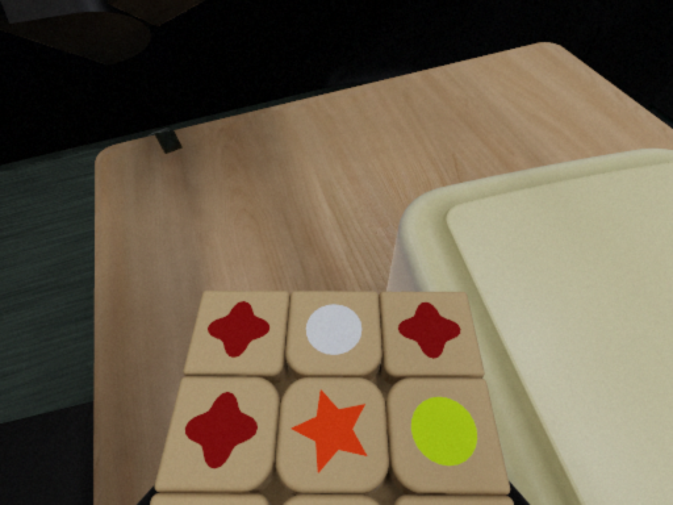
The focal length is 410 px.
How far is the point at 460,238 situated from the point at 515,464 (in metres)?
0.088

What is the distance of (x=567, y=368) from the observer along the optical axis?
143mm

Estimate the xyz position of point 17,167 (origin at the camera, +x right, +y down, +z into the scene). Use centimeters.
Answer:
(-113.6, -30.2, 145.4)

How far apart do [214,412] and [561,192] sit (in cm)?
18.3

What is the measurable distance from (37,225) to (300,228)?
4.227 feet

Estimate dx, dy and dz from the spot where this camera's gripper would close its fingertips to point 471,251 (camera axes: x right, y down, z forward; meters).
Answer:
(0.058, -0.048, 0.080)

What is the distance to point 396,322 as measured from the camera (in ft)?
0.268

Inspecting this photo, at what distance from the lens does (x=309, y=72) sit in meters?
1.531

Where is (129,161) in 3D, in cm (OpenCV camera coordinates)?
(-22.5, -9.9, 44.4)

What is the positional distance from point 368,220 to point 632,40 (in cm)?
146.9

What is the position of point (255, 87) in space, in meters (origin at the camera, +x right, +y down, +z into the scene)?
(-0.298, -0.608, 1.504)

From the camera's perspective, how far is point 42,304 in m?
1.118

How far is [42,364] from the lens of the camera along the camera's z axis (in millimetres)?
1016

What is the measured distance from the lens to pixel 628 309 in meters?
0.155

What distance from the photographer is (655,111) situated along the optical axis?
4.902 ft

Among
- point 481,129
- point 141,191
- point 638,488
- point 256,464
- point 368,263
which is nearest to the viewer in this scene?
point 256,464

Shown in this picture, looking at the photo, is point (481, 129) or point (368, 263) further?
point (481, 129)

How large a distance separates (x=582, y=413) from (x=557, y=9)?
174.3 centimetres

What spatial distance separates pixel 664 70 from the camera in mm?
1261

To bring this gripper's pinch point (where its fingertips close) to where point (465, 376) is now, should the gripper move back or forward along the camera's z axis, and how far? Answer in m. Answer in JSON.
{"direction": "back", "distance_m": 0.018}

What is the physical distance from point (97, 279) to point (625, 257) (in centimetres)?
37.6

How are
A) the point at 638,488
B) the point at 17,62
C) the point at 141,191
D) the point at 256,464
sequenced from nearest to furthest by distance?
the point at 256,464
the point at 638,488
the point at 141,191
the point at 17,62

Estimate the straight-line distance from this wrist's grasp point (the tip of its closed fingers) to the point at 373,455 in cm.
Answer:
3.1

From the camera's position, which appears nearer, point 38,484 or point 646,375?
point 646,375

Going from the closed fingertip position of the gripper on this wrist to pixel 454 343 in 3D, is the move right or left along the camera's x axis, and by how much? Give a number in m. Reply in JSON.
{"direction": "right", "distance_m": 0.023}

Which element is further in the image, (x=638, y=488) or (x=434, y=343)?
(x=638, y=488)

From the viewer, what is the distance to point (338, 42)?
4.831 ft
